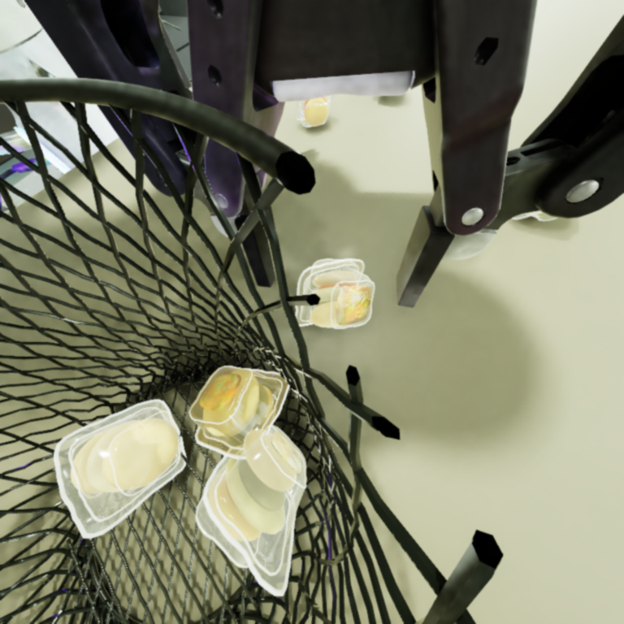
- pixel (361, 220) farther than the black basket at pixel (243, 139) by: 13.4 cm
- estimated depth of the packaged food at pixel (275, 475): 6.5 cm
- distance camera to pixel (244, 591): 7.8 cm
